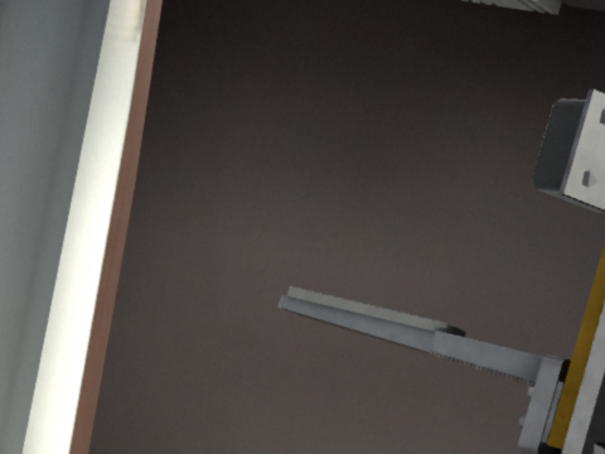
Of the surface at (590,378) and the surface at (76,121), the more distant from the viewpoint is the surface at (76,121).
The z-distance from the camera to the surface at (35,69) is seventy-nine centimetres.
The surface at (32,102) lies at roughly seventy-eight centimetres from the camera.
From where the picture was taken, the surface at (86,68) is about eighty centimetres away.
The surface at (18,252) and the surface at (76,121) sit about five centimetres from each other.
From the lens, the surface at (43,271) is about seventy-seven centimetres away.
